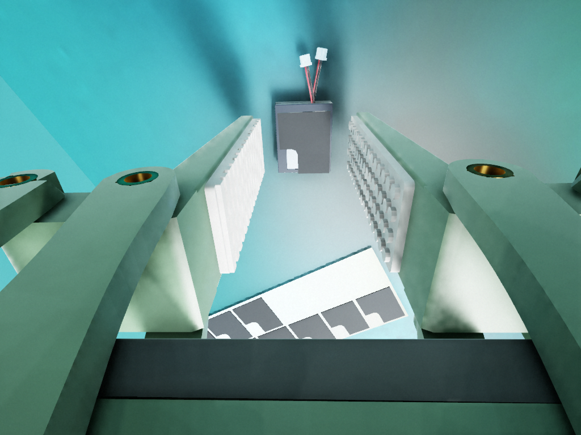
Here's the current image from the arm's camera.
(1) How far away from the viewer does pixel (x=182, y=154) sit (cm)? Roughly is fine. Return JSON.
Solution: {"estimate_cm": 15}
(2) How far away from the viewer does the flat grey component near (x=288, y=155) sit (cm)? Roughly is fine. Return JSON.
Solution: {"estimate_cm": 14}
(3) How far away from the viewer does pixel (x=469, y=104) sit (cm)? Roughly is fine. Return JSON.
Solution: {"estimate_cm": 13}
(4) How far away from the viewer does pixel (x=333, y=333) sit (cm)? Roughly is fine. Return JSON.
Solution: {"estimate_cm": 20}
